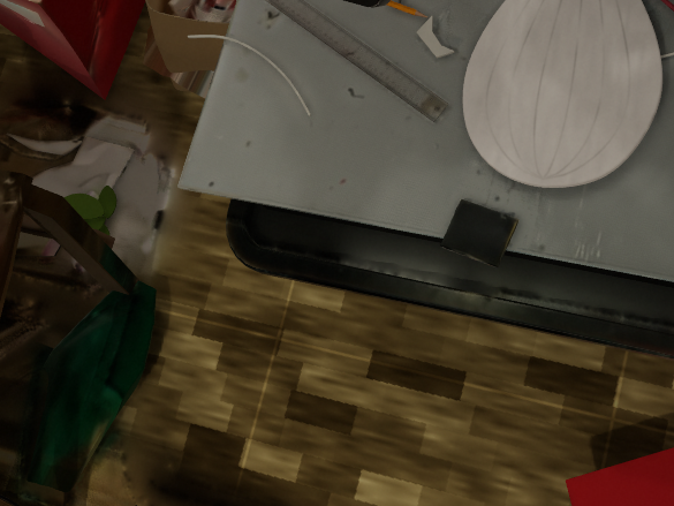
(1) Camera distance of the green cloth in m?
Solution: around 1.73 m
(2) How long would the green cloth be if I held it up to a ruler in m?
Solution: around 0.39 m
